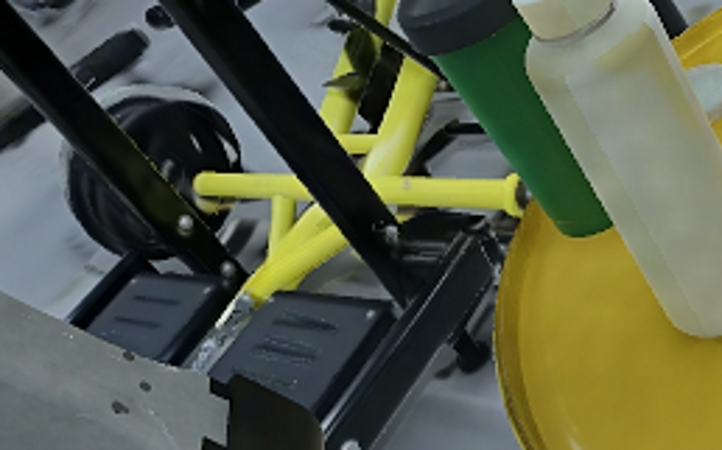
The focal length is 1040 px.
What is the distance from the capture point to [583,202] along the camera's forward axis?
0.688m

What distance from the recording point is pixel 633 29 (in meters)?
0.477

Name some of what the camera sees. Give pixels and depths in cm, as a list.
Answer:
- white bottle cap (563, 1): 47.1 cm

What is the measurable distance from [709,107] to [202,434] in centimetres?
44.4

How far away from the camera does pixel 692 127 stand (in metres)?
0.505

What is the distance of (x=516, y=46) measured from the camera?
0.619 m

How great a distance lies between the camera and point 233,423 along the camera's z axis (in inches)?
18.95

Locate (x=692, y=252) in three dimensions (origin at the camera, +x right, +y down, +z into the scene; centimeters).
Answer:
(17.6, 1.5, 53.5)

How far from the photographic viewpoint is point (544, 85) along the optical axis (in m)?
0.498

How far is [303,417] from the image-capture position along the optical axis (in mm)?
516

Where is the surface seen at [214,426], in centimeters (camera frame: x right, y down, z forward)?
(-6.2, 8.8, 47.8)

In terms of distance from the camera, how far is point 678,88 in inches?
19.55
